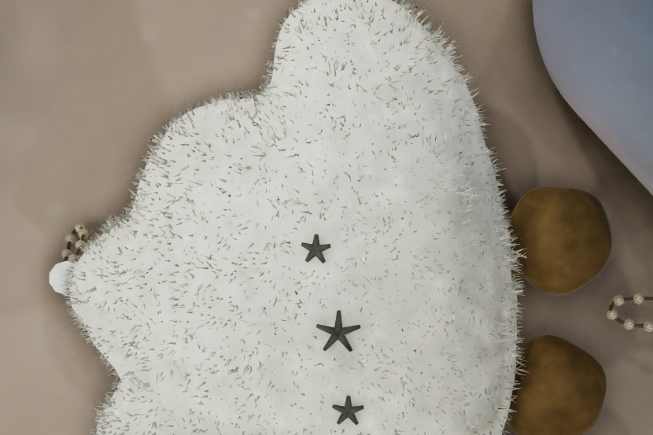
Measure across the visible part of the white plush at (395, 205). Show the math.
True size: about 8.3 cm
Endpoints: (126, 205), (602, 205)
Apparent size = 602 - 126 = 476 px
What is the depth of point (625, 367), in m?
0.20
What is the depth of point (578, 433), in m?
0.17
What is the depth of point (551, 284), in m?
0.17
